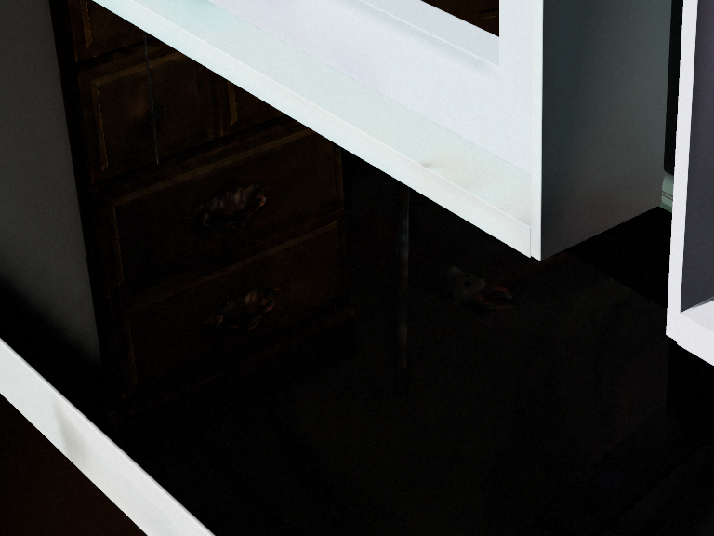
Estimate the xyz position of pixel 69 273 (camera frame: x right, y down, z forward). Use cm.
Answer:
(-34.7, 0.6, 211.8)

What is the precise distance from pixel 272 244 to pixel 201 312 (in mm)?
126

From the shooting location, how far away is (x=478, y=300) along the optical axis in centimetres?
243.1

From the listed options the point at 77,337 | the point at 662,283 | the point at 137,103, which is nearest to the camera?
the point at 662,283

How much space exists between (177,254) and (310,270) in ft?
0.70

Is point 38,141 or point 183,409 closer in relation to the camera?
point 38,141

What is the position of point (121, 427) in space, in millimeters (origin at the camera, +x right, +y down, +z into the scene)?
(-290, 196, 2168)

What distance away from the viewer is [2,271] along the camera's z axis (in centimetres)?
231.4

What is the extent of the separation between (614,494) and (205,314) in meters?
0.57

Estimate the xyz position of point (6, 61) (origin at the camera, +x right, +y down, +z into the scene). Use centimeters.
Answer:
(-41.1, -24.1, 204.7)

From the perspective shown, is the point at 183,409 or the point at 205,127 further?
the point at 183,409

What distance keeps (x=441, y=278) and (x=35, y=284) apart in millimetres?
582

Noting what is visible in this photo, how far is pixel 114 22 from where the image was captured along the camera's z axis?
191.5 centimetres

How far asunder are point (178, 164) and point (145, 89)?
4.60 inches

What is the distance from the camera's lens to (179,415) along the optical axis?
2220 mm

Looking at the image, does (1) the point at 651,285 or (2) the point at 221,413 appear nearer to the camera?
(1) the point at 651,285

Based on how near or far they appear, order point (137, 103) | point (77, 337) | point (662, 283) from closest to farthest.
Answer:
point (662, 283)
point (137, 103)
point (77, 337)

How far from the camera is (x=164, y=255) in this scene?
2.10 meters

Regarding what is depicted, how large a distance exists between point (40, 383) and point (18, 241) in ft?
0.60

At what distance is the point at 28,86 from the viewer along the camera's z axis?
201.7 cm

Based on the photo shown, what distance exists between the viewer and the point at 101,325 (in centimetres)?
211.0

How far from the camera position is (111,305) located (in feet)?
6.84

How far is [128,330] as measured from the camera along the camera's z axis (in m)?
2.11
